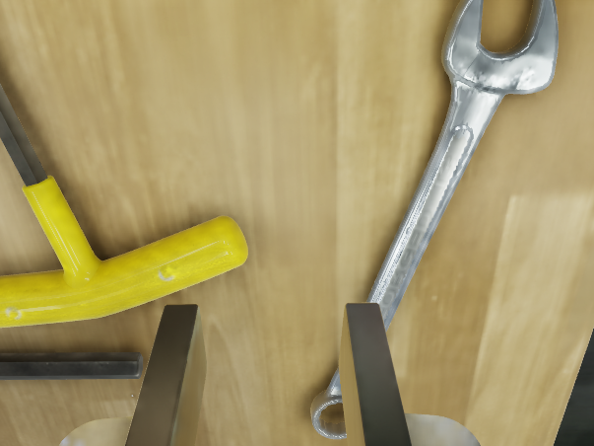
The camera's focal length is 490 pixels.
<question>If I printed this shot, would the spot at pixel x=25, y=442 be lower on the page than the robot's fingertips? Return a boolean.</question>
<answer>True.</answer>
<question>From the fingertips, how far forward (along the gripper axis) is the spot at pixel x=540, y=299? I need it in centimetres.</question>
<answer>About 5.3 cm along the axis.</answer>
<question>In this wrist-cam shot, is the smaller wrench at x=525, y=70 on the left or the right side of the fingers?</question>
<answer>Right, judging by the image.</answer>
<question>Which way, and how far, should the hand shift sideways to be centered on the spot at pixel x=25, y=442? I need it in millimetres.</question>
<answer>It comes to 108 mm to the left.</answer>
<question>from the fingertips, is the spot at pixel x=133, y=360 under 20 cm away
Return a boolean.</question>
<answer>true</answer>
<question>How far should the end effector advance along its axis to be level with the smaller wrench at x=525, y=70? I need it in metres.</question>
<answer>Estimated 0.054 m.</answer>
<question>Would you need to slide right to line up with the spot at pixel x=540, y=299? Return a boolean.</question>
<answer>true</answer>
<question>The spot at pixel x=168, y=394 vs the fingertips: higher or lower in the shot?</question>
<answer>In the shot, the spot at pixel x=168, y=394 appears lower than the fingertips.</answer>
